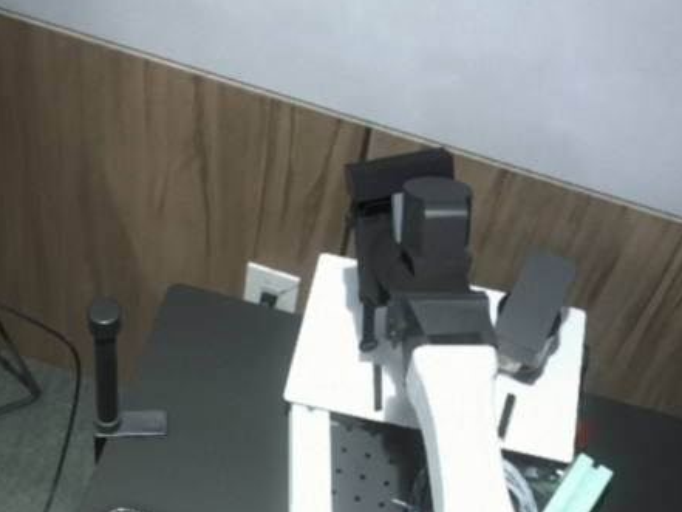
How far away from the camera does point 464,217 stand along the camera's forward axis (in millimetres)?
1127

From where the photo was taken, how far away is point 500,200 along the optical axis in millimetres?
1881

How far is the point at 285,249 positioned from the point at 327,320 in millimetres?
601

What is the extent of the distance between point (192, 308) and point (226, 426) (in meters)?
0.152

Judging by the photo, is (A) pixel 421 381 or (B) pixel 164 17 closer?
(A) pixel 421 381

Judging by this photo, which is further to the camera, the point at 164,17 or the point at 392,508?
the point at 164,17

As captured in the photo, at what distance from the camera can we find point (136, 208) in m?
2.134

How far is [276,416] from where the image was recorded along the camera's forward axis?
150.1cm

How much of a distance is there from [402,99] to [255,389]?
0.462m

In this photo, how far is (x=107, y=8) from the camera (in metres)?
1.812

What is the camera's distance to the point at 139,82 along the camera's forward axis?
1.908m

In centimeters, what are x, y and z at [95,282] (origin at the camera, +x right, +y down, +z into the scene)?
(-40.2, 4.3, 232.9)

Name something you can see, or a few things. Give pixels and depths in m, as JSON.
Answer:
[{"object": "grey block", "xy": [543, 302], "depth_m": 1.436}]

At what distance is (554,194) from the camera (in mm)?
1841

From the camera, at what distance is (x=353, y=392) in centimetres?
146.2

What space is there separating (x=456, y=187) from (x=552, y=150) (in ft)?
2.105

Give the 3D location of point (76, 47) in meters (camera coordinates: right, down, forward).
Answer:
(-0.351, -0.278, 1.889)
